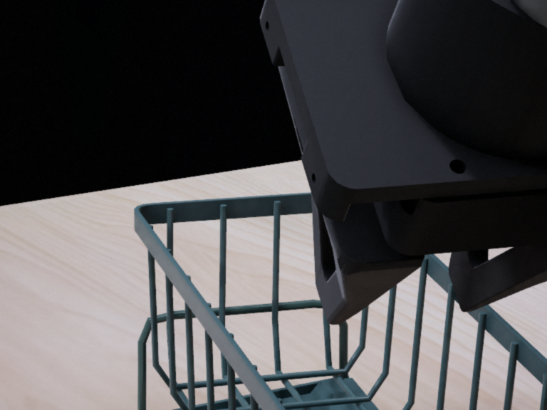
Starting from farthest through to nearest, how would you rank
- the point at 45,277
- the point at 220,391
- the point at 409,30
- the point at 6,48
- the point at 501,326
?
the point at 6,48 > the point at 45,277 > the point at 220,391 > the point at 501,326 > the point at 409,30

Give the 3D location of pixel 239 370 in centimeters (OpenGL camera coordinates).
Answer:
(-1.0, -5.1, -66.7)

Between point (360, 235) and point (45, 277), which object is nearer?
point (360, 235)

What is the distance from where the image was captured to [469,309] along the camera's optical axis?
591 mm

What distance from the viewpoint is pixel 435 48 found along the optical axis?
19.02 inches

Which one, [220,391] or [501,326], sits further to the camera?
[220,391]

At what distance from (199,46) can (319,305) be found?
1598 millimetres

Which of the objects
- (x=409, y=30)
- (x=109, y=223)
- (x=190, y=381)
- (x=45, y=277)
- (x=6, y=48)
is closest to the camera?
(x=409, y=30)

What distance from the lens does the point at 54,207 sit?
1124mm

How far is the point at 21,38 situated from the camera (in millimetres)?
2284

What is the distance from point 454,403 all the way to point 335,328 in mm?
95

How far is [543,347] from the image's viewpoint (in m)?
0.955

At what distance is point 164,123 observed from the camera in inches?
95.20

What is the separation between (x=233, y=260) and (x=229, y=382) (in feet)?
1.191

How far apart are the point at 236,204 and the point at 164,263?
0.067 m

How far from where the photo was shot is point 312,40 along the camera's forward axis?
0.505 meters

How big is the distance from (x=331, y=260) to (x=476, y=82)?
0.353ft

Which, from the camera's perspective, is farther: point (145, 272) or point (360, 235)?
point (145, 272)

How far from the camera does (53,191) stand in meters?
2.349

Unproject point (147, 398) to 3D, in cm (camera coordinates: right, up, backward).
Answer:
(-5.2, -7.9, -89.0)

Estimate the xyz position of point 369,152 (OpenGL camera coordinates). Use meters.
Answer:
(0.022, 0.012, -0.489)

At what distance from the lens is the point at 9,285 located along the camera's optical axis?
1013 mm

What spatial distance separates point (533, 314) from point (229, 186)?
0.761 ft
